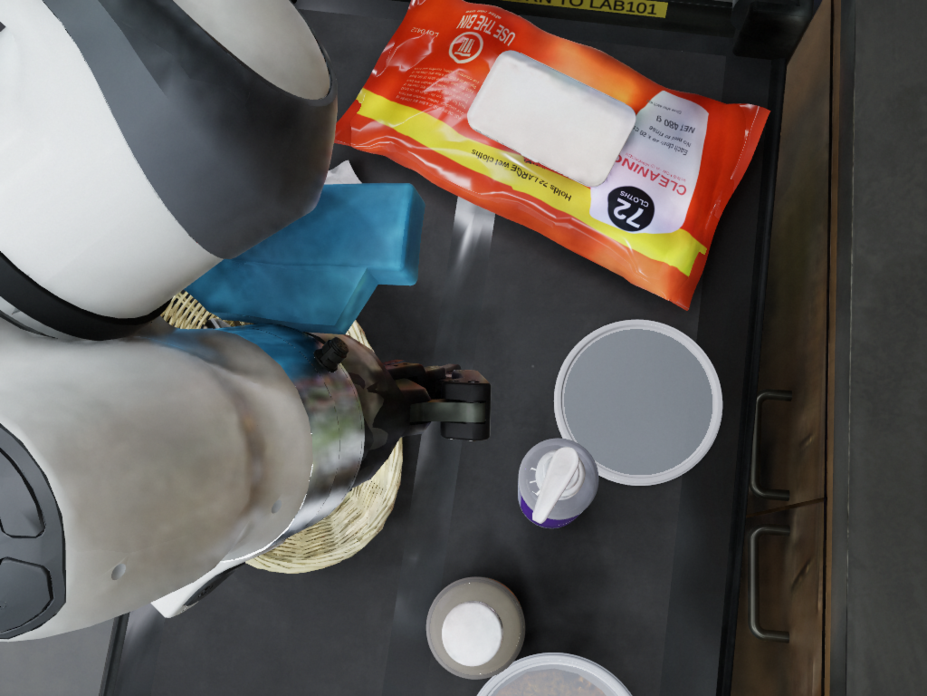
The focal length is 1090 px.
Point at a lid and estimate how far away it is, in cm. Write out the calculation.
Position in the image: (672, 419)
Edge pixels: (581, 340), (698, 461)
Span in the image = √((698 − 581)² + (461 − 340)²) = 168 px
Actual span ≈ 11.9 cm
Distance from the camera = focal length × actual span ÷ span in the image = 1090 × 11.9 ÷ 168 = 77.2 cm
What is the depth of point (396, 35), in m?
0.822
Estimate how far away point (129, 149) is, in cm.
29.9
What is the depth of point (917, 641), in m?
0.705
